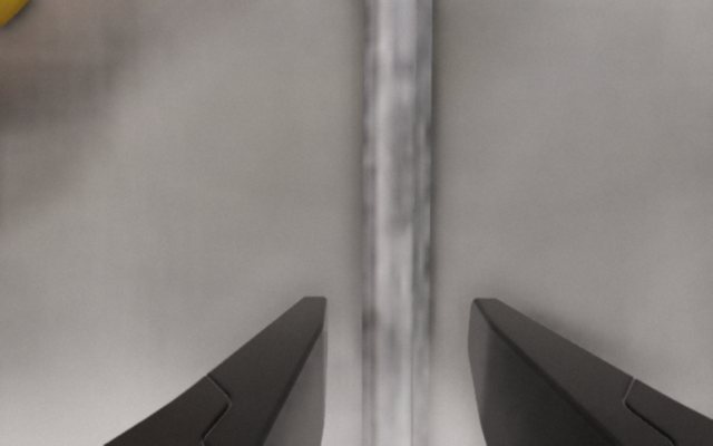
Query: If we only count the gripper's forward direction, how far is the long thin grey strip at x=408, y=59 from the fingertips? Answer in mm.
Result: 18
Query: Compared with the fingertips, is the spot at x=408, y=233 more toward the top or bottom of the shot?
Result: top
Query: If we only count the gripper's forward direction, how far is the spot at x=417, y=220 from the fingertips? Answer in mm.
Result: 14
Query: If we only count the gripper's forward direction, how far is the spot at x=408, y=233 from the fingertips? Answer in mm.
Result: 9
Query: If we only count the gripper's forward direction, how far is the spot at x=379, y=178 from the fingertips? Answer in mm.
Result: 12
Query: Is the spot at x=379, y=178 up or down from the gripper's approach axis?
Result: up
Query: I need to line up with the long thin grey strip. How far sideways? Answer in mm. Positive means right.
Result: 2
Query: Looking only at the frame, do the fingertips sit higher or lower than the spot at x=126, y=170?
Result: lower
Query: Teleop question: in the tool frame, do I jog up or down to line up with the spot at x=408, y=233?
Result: up
